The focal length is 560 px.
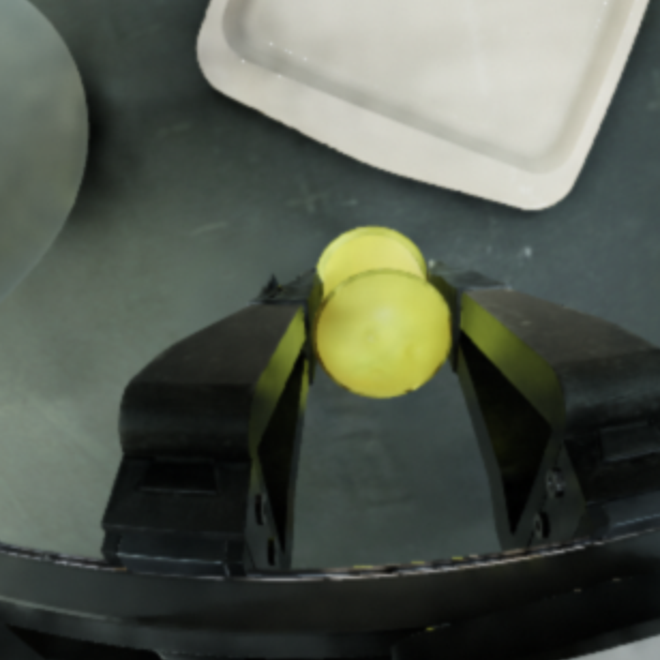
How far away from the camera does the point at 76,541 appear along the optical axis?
0.289 metres

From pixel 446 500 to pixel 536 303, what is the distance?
18.9cm

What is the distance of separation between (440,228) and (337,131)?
0.186ft

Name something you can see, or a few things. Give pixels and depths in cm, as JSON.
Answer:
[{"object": "yellow cylinder", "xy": [373, 324], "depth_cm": 12.2}]

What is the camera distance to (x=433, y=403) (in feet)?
0.808

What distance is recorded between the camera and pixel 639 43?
0.179 m

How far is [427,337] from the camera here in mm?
125

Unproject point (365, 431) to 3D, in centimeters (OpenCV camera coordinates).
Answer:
(1.5, 4.6, 25.2)

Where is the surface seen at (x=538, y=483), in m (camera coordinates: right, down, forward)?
(0.034, 0.026, 0.087)

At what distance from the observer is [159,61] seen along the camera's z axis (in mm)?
184

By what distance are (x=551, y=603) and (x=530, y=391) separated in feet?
0.147

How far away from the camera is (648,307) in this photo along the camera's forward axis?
0.749 ft

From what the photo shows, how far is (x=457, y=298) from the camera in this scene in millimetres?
123

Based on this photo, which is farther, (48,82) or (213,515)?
(48,82)

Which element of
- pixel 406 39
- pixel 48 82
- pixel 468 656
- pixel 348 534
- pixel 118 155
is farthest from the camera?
pixel 348 534

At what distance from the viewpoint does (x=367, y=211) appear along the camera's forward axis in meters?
0.209

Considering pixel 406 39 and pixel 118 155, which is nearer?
pixel 406 39

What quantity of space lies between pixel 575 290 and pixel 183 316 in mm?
165
